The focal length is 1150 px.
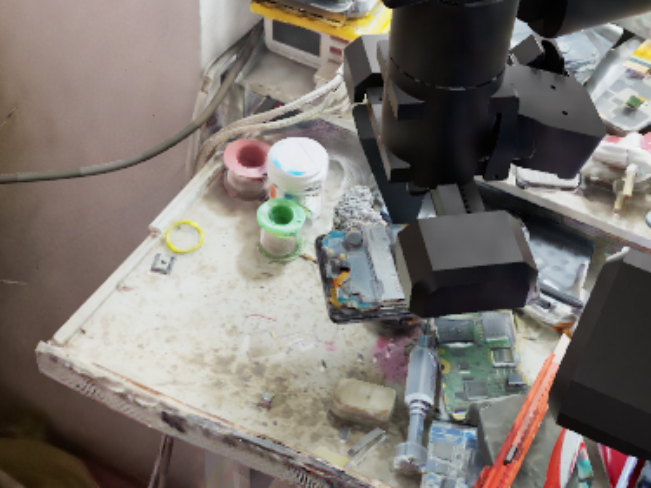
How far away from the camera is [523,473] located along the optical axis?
59.0 centimetres

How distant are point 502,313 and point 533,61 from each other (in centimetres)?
16.9

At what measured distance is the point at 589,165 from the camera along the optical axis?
70.6 centimetres

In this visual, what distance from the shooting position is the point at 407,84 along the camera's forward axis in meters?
0.531

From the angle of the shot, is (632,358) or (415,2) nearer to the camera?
(632,358)

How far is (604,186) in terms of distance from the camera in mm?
715

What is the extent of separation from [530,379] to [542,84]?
0.176m

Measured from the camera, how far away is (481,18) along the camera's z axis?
0.495 metres

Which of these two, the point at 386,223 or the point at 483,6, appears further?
the point at 386,223

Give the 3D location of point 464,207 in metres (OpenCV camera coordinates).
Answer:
(0.068, -0.018, 0.558)

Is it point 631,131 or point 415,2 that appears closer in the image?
point 415,2

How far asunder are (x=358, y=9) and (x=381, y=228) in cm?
15.9

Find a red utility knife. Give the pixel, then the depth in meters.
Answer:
(521, 435), 0.599 meters

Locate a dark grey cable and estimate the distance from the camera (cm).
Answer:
[191,129], 76.2 cm

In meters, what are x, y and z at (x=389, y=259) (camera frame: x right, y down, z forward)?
(0.036, 0.009, 0.648)

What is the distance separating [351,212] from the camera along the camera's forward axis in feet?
2.340

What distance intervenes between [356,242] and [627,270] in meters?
0.299

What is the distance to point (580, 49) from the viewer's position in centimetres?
73.9

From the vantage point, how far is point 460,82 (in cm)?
52.0
